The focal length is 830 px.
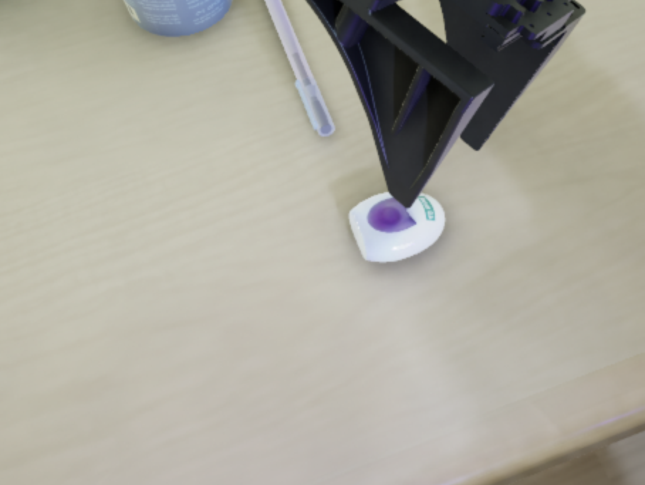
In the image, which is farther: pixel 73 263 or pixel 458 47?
pixel 73 263

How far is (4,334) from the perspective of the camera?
44.8cm

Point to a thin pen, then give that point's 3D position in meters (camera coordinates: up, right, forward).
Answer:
(284, 24), at (0.143, -0.025, 0.545)

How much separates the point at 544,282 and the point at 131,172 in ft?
0.816

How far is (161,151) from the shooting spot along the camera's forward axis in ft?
1.668

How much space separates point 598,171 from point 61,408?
320 millimetres

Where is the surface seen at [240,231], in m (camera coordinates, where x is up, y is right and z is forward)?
(0.006, -0.046, 0.472)

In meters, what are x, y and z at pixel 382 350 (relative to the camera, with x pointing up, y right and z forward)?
(-0.055, 0.031, 0.426)

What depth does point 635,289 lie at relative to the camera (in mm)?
433

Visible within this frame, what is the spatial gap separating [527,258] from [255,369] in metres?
0.158

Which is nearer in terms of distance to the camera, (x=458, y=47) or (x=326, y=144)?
(x=458, y=47)

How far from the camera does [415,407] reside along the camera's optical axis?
1.339ft

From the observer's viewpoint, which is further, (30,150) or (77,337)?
(30,150)

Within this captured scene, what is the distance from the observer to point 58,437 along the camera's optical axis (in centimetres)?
41.5

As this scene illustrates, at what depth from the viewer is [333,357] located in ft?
1.397

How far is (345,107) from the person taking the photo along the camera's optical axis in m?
0.516

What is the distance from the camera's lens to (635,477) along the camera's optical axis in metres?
1.129

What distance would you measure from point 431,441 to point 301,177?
0.174 meters
